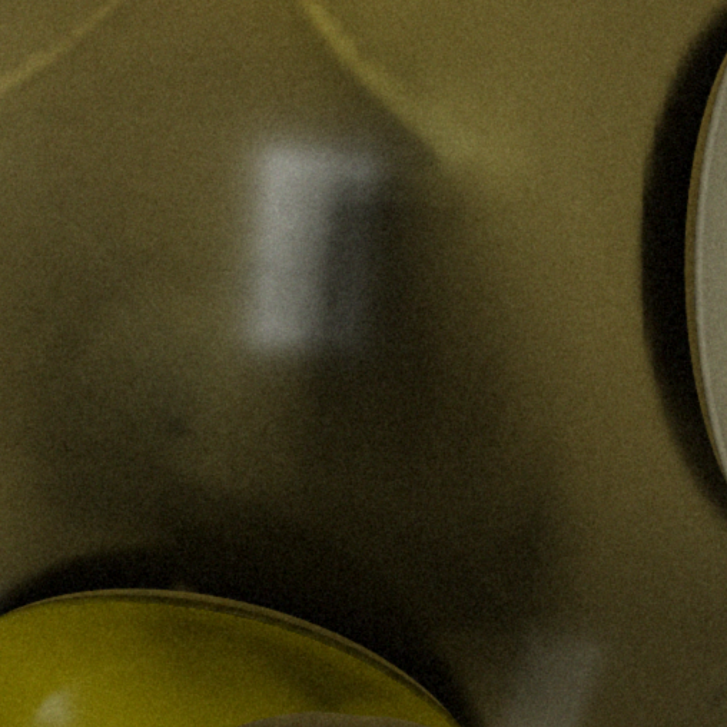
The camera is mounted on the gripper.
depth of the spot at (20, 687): 16.9 centimetres.
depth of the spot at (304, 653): 16.7 centimetres.
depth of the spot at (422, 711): 16.5 centimetres.
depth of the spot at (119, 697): 17.3 centimetres.
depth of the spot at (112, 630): 16.5 centimetres.
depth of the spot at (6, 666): 16.4 centimetres.
